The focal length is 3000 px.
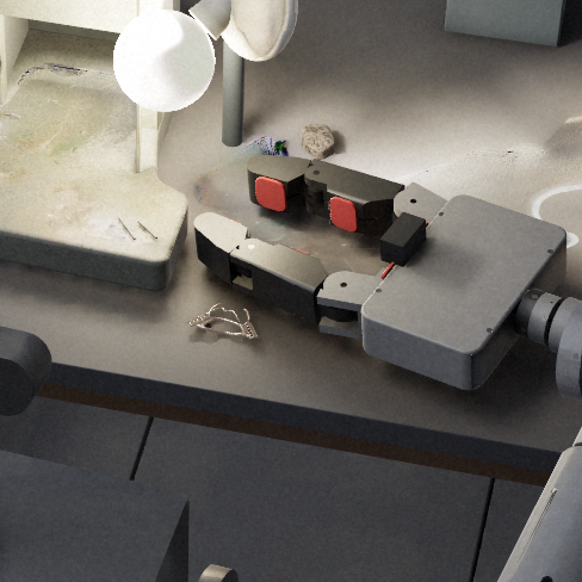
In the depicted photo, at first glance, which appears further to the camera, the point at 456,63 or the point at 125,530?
the point at 456,63

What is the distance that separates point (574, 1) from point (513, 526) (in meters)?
0.710

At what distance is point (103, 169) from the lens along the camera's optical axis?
8.752ft

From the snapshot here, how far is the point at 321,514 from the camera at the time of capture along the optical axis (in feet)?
11.067

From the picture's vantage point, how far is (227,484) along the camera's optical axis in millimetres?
3399

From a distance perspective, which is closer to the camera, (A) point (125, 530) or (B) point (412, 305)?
(A) point (125, 530)

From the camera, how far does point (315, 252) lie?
2.665m

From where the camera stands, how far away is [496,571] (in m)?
3.324

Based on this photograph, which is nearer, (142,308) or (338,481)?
(142,308)

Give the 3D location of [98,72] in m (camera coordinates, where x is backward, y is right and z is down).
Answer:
(-2.758, -0.177, -0.201)

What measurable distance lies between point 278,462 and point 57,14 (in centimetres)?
92.6

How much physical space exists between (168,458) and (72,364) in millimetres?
874

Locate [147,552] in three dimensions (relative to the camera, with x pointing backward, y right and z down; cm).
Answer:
(-208.6, -10.0, 18.2)

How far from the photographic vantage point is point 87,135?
2.698m

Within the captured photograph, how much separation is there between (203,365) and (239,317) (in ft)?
0.212

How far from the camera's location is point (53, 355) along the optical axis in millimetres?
2567

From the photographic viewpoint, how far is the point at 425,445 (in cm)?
253.8

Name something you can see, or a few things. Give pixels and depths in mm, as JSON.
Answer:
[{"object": "speckled stone", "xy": [323, 144], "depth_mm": 2745}]
